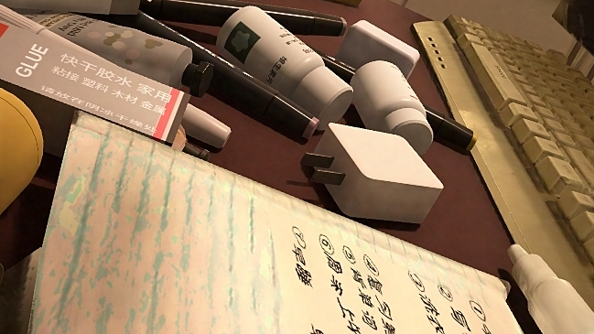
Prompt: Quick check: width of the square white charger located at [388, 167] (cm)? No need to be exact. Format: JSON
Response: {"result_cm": 7}

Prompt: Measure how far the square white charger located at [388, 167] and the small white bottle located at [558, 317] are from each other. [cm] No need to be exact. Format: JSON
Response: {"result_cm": 10}

